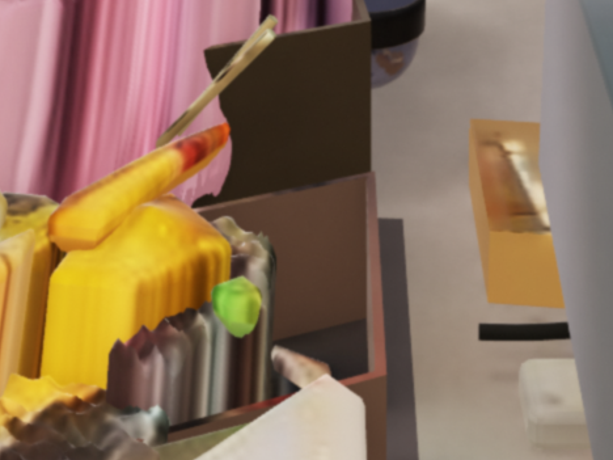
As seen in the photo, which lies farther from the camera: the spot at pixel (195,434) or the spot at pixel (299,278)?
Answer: spot at pixel (299,278)
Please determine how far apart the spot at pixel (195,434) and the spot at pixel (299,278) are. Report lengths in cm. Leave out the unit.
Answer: 24.0
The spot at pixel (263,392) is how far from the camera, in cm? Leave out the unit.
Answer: 74.6
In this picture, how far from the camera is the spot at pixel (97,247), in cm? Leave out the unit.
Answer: 73.5
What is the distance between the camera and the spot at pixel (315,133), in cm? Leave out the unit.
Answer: 94.1
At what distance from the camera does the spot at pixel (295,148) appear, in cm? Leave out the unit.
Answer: 93.9
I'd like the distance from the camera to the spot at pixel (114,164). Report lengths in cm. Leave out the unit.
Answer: 84.2
